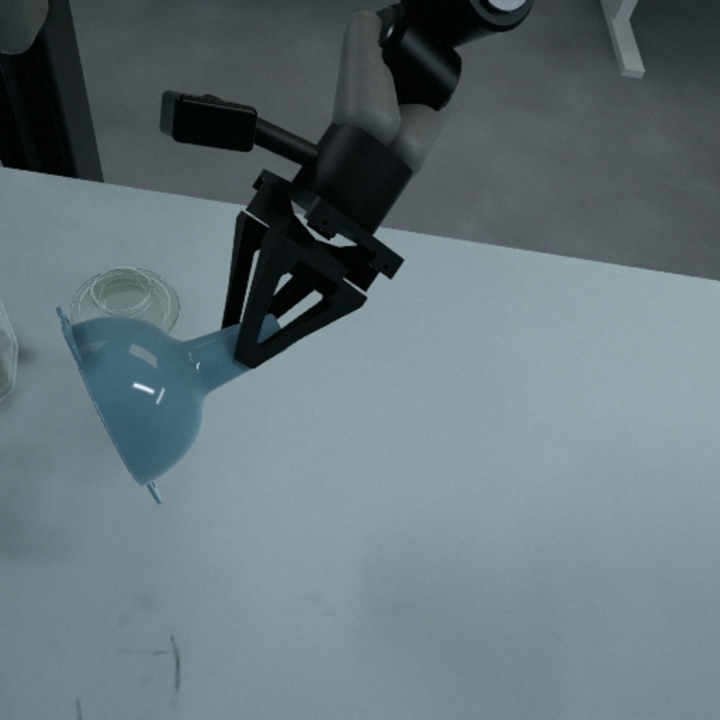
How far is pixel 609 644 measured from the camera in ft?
1.882

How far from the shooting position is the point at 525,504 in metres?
0.634

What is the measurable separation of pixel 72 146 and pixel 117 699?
2.410ft

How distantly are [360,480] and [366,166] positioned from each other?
12.22 inches

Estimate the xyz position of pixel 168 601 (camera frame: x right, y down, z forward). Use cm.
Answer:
(-14.5, 18.2, 54.6)

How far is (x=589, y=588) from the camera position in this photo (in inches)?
23.55

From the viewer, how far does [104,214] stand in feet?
2.488

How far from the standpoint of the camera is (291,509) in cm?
60.1

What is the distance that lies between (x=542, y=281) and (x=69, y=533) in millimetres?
530

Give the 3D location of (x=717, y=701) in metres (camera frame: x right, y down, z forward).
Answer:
(0.277, 0.264, 0.560)

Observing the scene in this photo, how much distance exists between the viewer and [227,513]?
0.591m

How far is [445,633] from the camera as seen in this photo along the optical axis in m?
0.561

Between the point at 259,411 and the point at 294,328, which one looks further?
the point at 259,411

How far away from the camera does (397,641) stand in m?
0.552

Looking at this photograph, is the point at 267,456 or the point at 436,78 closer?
the point at 436,78

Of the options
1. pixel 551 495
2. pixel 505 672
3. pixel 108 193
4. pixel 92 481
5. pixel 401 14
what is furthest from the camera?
pixel 108 193

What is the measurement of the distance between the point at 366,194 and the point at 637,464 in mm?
418
